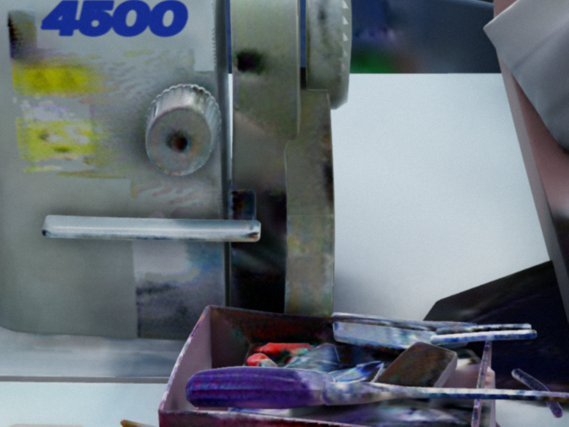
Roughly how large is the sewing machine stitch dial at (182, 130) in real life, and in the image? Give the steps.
Real span ~ 4.7 cm
Edges: (182, 84), (182, 175)
Span in the image = 175 - 84 = 91 px
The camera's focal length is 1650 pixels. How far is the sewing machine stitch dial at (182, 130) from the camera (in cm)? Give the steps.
Depth = focal length * real span / span in the image = 1650 * 4.7 / 91 = 85.2 cm
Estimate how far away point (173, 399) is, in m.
0.80
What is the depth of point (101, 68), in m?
0.86
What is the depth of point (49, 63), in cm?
86.6
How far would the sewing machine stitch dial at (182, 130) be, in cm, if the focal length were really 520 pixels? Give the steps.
Depth = focal length * real span / span in the image = 520 * 4.7 / 91 = 26.9 cm
